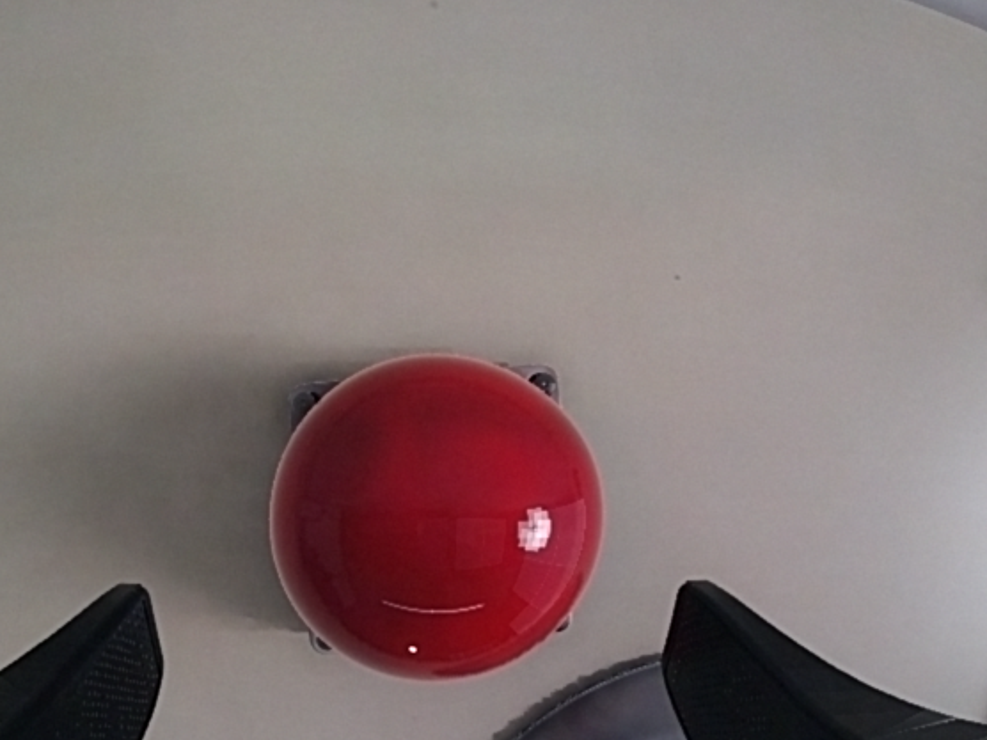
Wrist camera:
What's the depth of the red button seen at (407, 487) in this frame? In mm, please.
157
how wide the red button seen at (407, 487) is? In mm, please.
84
